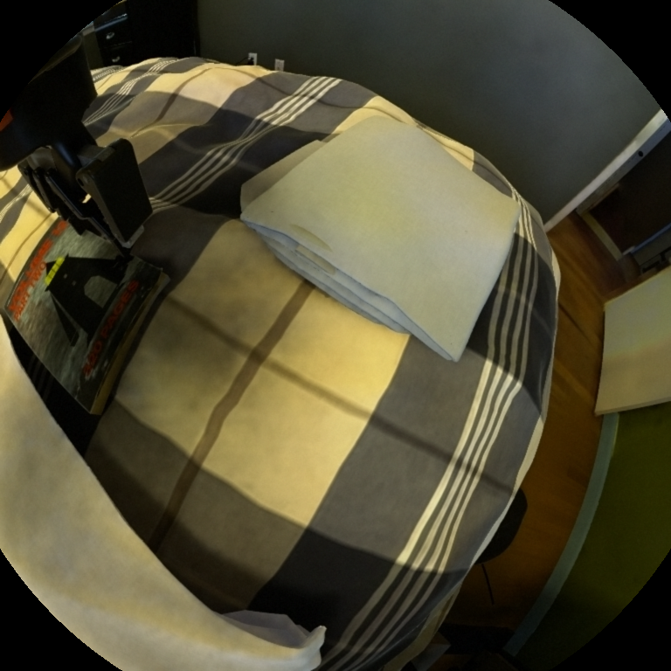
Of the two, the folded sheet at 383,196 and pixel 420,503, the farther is the folded sheet at 383,196.
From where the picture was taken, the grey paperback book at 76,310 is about 13.1 cm away.
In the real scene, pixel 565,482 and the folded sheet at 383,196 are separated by 147.1 cm, point to point.
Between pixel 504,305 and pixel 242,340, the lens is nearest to pixel 242,340.
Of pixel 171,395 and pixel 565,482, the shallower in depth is pixel 171,395.
